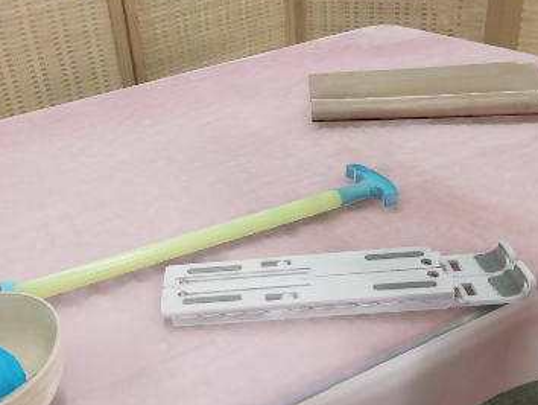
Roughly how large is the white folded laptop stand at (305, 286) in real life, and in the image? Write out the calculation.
True size ≈ 27.5 cm
Opposite edges: (162, 297), (528, 269)
Size in the image = sqrt((528 - 162)^2 + (297 - 269)^2) = 367 px
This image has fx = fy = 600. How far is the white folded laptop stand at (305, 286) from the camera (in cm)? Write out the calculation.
Distance from the camera = focal length * true size / size in the image = 600 * 27.5 / 367 = 45.0 cm
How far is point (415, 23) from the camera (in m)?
1.352
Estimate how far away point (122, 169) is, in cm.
72.9
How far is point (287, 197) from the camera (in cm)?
61.9
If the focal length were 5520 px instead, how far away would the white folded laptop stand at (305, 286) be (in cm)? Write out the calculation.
Distance from the camera = focal length * true size / size in the image = 5520 * 27.5 / 367 = 413.6 cm
